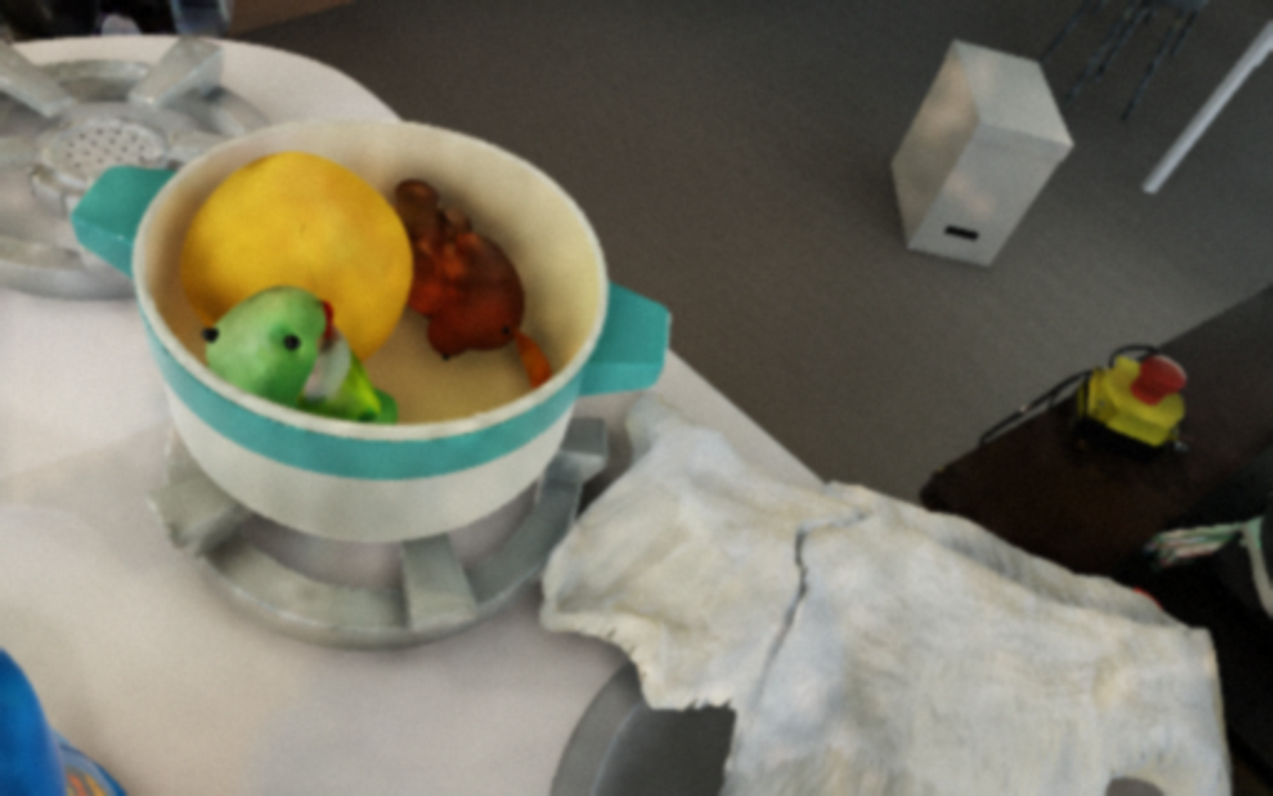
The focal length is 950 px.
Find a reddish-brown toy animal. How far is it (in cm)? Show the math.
Position in the image: (461, 302)
Endpoints: (419, 313), (512, 261)
Size in the image = √((512 - 419)² + (313 - 261)²) = 107 px
Actual size ≈ 3.4 cm
Depth = focal length · actual size / size in the image = 950 · 3.4 / 107 = 30.2 cm
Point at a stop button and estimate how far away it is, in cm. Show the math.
Position in the image: (1139, 399)
Endpoints: (1128, 361), (1128, 457)
Size in the image = 457 - 361 = 96 px
Actual size ≈ 9.1 cm
Depth = focal length · actual size / size in the image = 950 · 9.1 / 96 = 90.1 cm
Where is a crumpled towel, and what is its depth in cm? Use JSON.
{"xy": [747, 585], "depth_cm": 27.6}
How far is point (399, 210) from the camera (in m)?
0.301
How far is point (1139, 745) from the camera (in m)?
0.270
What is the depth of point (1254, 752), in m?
0.704
